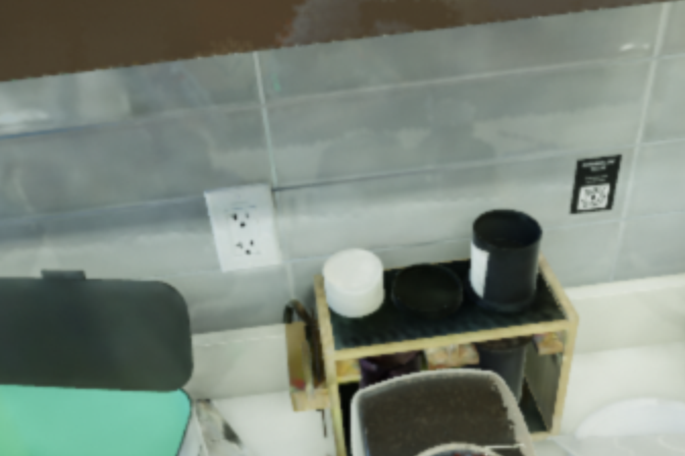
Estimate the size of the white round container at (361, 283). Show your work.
Real size ≈ 7.5 cm
Edge pixels: (353, 248), (353, 317)
Size in pixels = 317 − 248 = 69 px
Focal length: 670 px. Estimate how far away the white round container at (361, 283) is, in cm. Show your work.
Depth = focal length × real size / size in pixels = 670 × 7.5 / 69 = 72.8 cm
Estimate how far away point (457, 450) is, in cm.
56.4
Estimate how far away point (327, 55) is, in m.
0.651
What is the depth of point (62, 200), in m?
0.720
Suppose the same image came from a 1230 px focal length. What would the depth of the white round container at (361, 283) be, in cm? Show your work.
Depth = focal length × real size / size in pixels = 1230 × 7.5 / 69 = 133.7 cm
